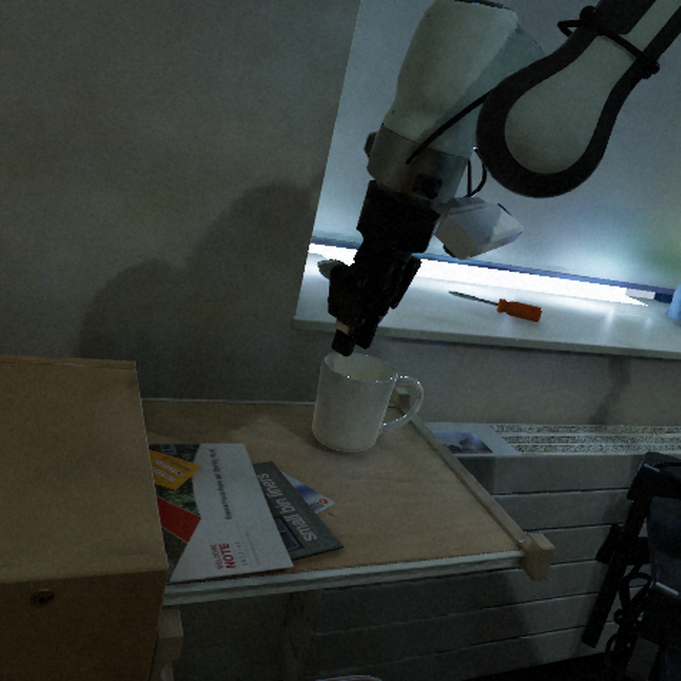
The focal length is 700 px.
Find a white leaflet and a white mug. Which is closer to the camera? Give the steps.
White leaflet: pixel (231, 541), depth ≈ 61.3 cm
White mug: pixel (346, 408), depth ≈ 80.7 cm
Comparison: 61.3 < 80.7
Closer to the camera: white leaflet
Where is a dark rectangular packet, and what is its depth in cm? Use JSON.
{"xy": [299, 528], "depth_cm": 65.9}
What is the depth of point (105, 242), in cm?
89.3
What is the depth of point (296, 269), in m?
1.019
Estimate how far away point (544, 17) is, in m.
1.515
